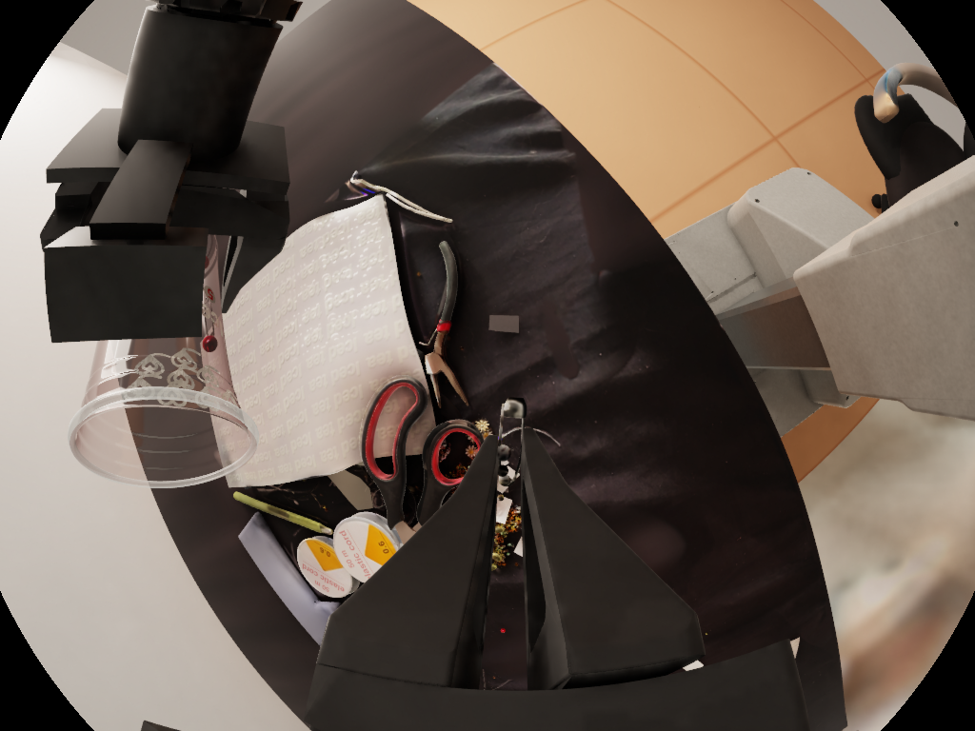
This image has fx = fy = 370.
The approach-axis offset between the TCP and the black handled scissors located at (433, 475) is 8.1cm.
I need to move sideways to line up with the black handled scissors, and the move is 4.8cm left.
The straight-line distance between the gripper tips and the grey handled pliers is 15.1cm.
Measured along the approach axis, the fingertips are short of the elastic cord spool located at (322, 578) by 3.4cm.
